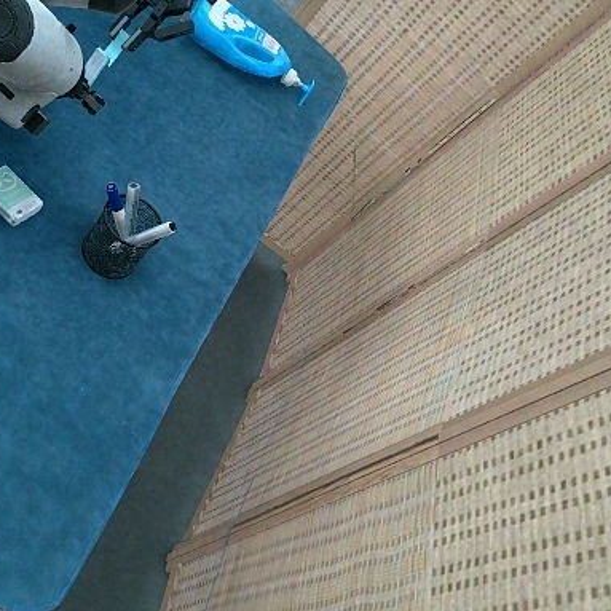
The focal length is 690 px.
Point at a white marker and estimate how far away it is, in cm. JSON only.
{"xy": [163, 230], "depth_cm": 95.3}
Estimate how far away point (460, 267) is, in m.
1.384
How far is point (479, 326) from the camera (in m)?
1.159
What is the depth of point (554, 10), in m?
1.503
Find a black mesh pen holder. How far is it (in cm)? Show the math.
Location: (102, 265)
Edge pixels: (91, 229), (138, 263)
Size in the image = sqrt((138 - 91)**2 + (263 - 229)**2) = 58 px
Actual size ~ 8.1 cm
Distance = focal length * actual size / size in the image = 690 * 8.1 / 58 = 96.4 cm
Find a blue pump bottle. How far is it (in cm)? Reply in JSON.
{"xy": [241, 50], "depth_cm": 140.5}
